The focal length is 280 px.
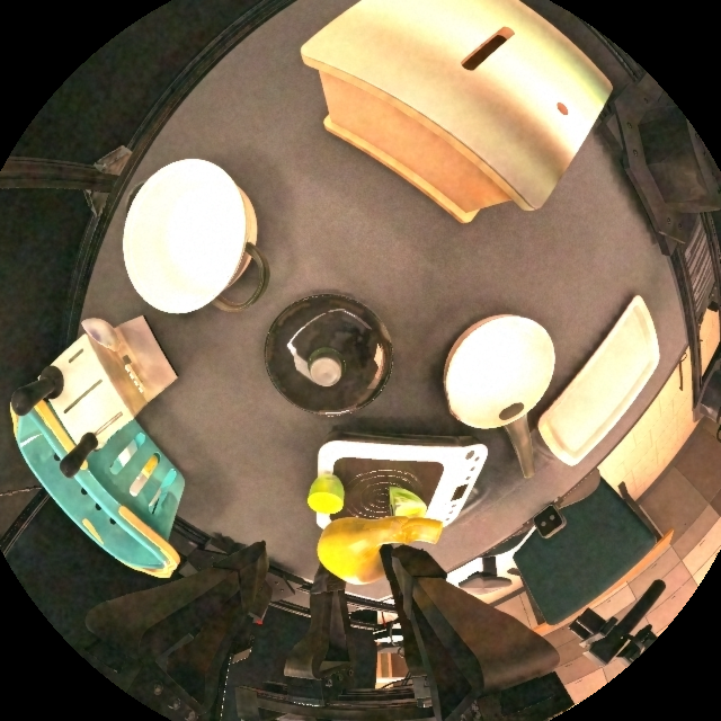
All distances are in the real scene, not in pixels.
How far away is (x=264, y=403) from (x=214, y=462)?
0.124 metres

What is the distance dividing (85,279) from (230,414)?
0.251m

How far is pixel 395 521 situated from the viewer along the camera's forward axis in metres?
0.086

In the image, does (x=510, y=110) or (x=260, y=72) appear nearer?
(x=510, y=110)

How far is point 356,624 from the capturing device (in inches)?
20.84

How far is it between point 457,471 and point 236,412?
0.242 meters

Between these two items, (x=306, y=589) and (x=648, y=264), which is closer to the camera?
(x=648, y=264)

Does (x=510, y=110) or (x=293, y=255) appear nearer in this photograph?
(x=510, y=110)

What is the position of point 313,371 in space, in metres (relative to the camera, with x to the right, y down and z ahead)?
(-0.037, 0.008, 0.220)

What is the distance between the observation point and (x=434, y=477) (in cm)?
26.5

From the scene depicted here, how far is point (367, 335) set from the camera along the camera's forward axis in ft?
0.743

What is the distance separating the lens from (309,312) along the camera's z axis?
21.9 centimetres

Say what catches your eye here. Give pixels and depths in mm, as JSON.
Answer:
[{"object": "white pot", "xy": [174, 211], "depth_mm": 189}, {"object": "black pot lid", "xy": [343, 353], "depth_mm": 230}, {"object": "tray", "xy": [622, 375], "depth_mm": 262}, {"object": "wooden box", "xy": [487, 103], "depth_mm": 85}, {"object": "white pan", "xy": [510, 347], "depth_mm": 246}]

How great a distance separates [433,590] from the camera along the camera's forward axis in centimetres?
6.0

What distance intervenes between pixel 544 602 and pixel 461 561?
625 mm

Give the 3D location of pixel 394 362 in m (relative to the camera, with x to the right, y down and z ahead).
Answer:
(0.031, 0.002, 0.255)

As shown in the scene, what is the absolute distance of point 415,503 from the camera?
0.241 m

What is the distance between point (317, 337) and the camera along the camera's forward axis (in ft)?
0.737
